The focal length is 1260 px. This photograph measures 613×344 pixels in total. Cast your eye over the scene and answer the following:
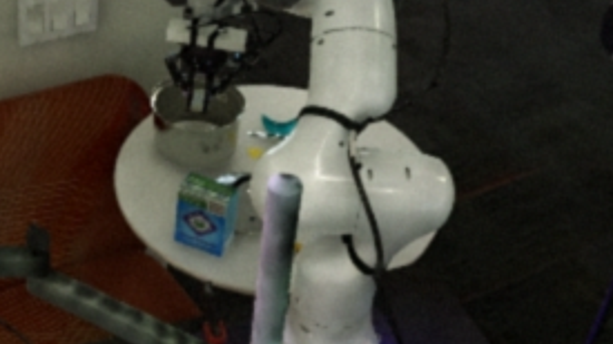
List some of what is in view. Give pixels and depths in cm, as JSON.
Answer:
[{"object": "blue green box", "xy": [203, 224], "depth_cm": 213.2}]

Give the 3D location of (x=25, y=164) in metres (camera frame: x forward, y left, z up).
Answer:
(2.331, 0.519, 0.014)

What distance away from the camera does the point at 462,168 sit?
362.5cm

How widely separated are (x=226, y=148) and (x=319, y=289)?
29.86 inches

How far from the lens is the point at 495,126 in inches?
149.86

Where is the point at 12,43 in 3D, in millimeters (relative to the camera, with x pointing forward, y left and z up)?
(2369, 551, 240)

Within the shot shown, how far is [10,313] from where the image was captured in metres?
2.398

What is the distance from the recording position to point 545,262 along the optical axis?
3.352 meters

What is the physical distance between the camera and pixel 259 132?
96.23 inches

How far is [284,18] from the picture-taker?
4.130 metres

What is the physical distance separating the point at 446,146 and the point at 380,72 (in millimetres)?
2147

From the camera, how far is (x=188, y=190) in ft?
6.910

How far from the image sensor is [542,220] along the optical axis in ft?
11.446
